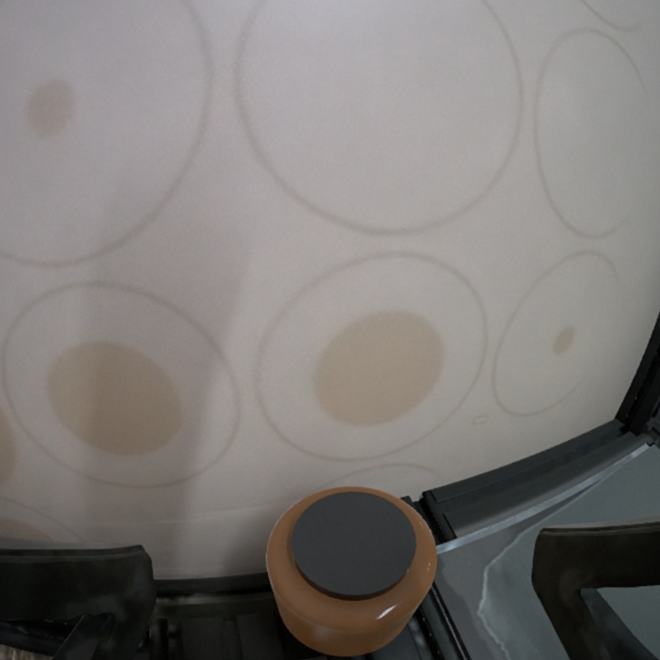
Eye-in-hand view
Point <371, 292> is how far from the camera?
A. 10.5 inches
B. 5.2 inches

B.

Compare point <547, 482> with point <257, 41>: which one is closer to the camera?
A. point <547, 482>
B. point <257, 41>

B.

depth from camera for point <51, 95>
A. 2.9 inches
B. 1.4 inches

A.

